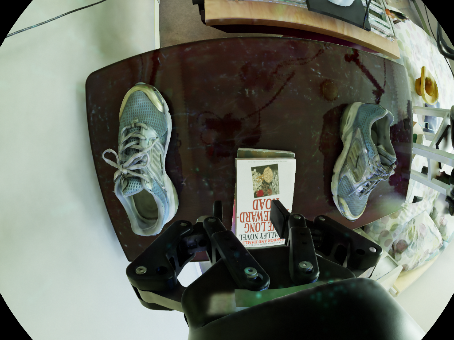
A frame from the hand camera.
Operator: How much lateral travel brings the tool tip in line with the spot at (139, 102), in centimetres? A rough figure will do.
Robot: left: 15cm
Operator: nearest to the jaws — the spot at (175, 135) or the thick book located at (245, 153)?
Robot: the thick book located at (245, 153)
Operator: How far must the fingertips go to be at the blue grey trainer located at (148, 181), in centimetres? A rough figure will do.
Robot: 14cm
Operator: To get the tool pointing straight at the spot at (104, 244), which way do I go and by how much, in centimetres? A rough figure will do.
Robot: left: 32cm, down: 18cm
Operator: How far is the spot at (104, 244) in front of your fingers, counting only the direction they point, in centimetres? A rough figure will do.
Robot: 16cm
Operator: Find the distance between the spot at (139, 102) and the camera. Answer in centimetres. A rough figure will do.
Robot: 25cm
